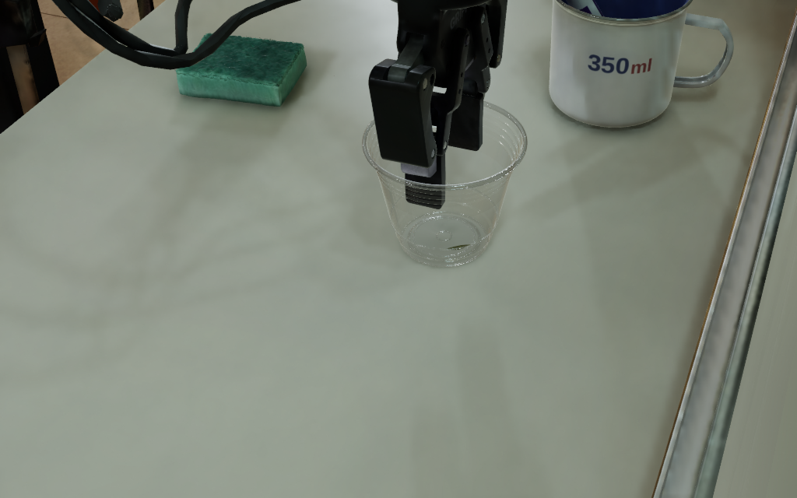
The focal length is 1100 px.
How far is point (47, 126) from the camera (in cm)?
79.0
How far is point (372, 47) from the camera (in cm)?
86.8
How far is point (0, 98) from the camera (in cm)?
104.5
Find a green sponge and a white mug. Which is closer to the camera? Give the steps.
Green sponge: at (226, 78), depth ≈ 79.9 cm
White mug: at (635, 40), depth ≈ 71.8 cm
Compare the depths: 71.8 < 79.9
Closer: white mug
